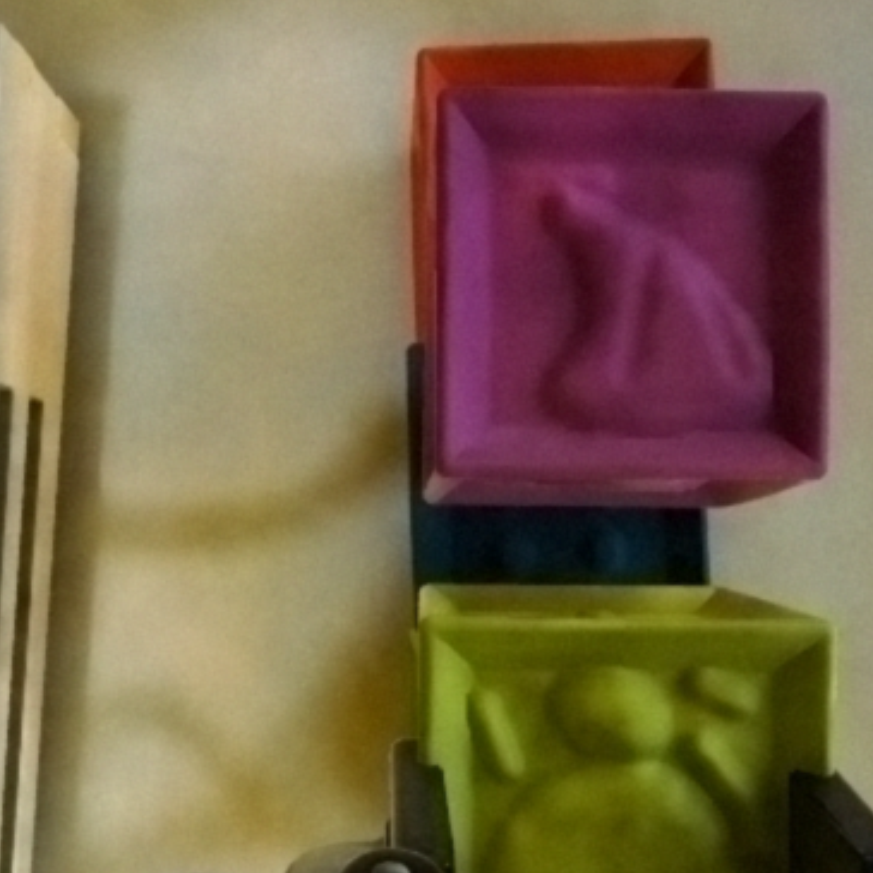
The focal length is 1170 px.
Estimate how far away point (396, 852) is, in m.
0.126
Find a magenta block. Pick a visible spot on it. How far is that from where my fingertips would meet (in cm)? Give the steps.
Where the fingertips would meet: at (597, 805), depth ≈ 17.1 cm
Magenta block: at (603, 346), depth ≈ 16.2 cm
Ahead = object depth - fingertip depth = 16.2 - 17.1 = -0.9 cm
Right of the fingertips ≈ -0.1 cm
Down from the fingertips ≈ -6.5 cm
Straight-line distance = √(ahead² + right² + down²) = √((-0.9)² + (-0.1)² + (-6.5)²) = 6.6 cm
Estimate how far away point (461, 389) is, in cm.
16.2
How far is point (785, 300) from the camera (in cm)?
16.2
